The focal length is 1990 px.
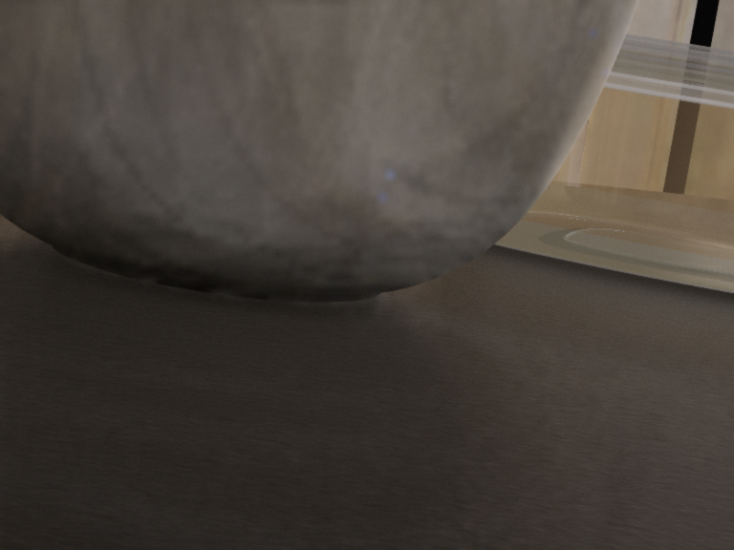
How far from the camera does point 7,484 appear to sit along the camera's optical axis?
0.241 m

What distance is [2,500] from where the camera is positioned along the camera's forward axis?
0.234 metres

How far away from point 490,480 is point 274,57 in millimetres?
103

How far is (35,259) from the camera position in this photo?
40.8 cm

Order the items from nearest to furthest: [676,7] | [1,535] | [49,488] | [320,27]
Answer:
[1,535], [49,488], [320,27], [676,7]

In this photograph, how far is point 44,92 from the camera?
0.364 m

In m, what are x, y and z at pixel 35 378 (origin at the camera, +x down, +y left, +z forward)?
(0.016, 0.050, 0.300)

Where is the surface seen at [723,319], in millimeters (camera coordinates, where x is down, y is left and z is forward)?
(11, -85, 476)

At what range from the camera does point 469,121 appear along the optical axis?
37.1cm

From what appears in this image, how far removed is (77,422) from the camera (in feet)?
0.910

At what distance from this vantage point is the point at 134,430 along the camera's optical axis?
0.278 m

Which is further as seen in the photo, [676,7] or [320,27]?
[676,7]

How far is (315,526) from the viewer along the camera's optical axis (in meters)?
0.244

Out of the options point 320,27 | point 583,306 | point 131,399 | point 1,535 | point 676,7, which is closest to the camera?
point 1,535

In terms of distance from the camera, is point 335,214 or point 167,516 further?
point 335,214

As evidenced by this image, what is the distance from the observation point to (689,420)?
347 mm

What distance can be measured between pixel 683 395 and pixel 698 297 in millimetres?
142

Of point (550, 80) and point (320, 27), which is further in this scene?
point (550, 80)

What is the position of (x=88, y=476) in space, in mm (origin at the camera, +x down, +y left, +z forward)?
(25, 35, 250)

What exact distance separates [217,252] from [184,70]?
40 millimetres

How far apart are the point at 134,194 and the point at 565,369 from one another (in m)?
0.087

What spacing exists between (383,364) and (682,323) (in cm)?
12.6

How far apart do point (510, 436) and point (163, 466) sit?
2.77 inches
